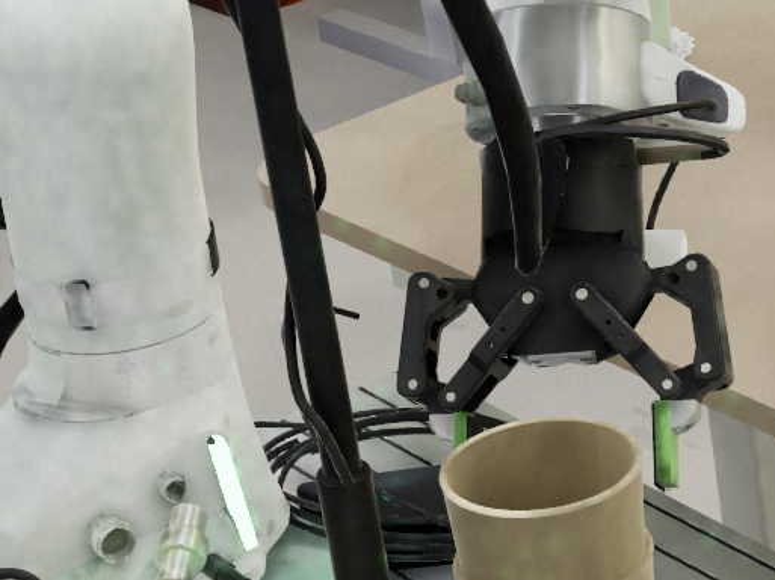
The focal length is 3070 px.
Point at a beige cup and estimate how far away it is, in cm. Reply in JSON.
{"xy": [550, 496], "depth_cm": 138.2}
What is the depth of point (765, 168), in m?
1.848
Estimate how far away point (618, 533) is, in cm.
131.3
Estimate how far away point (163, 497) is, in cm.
169.5
